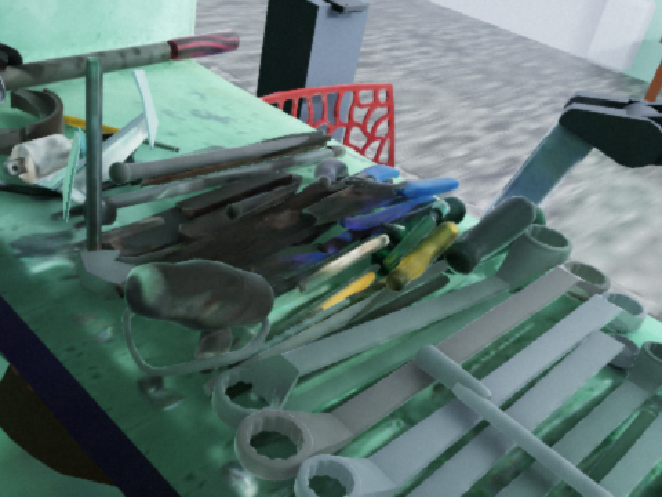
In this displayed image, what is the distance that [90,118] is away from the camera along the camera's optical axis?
0.448 metres

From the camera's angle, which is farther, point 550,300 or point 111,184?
point 111,184

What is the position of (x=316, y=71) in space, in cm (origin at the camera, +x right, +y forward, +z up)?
(-2.8, 135.1, 34.6)

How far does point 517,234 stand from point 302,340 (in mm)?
214

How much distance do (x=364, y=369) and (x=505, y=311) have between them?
0.403 ft

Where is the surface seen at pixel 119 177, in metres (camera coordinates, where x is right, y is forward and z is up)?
(-0.166, 0.540, 0.056)

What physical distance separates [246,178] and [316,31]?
2.475ft

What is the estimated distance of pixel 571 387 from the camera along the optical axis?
1.477 ft

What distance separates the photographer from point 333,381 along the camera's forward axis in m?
0.433

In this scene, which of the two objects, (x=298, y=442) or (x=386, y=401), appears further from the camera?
(x=386, y=401)

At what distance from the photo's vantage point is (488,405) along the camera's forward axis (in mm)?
411

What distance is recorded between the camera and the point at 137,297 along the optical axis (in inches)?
15.18

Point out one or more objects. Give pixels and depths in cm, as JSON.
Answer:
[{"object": "ring spanner", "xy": [378, 475], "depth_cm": 37.3}, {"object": "long bar", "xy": [58, 71], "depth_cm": 73.2}]

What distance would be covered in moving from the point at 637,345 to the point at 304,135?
0.355 meters

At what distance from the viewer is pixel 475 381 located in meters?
0.423

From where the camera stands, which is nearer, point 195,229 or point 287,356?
point 287,356

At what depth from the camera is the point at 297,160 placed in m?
0.668

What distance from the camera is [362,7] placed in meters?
1.306
